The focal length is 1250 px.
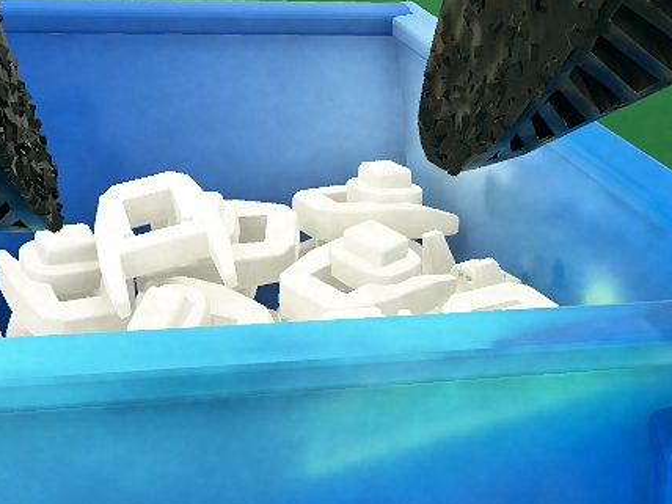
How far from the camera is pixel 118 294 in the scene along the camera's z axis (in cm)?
21.2

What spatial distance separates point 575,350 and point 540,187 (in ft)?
0.260

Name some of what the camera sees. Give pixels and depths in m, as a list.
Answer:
- white bracket (145, 197): 0.229 m

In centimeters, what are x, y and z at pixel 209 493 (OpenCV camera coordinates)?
(-1.6, 3.0, 15.5)

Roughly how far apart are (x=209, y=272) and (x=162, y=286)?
0.014m

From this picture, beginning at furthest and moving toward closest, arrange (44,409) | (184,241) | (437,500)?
(184,241) > (437,500) > (44,409)

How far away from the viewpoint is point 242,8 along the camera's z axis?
266 mm

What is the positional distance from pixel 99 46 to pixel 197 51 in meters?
0.020

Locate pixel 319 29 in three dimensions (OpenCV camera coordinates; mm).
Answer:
(-4, -48, 270)

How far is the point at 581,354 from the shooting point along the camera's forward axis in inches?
6.15

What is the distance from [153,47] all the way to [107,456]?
131 millimetres

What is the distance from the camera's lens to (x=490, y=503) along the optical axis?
0.551ft

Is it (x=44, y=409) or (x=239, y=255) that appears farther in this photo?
(x=239, y=255)

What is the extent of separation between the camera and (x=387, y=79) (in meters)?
0.276

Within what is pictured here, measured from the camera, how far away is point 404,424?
6.25 inches

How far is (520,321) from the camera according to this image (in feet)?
0.518

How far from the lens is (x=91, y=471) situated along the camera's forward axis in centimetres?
14.9

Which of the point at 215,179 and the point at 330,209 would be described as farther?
the point at 215,179
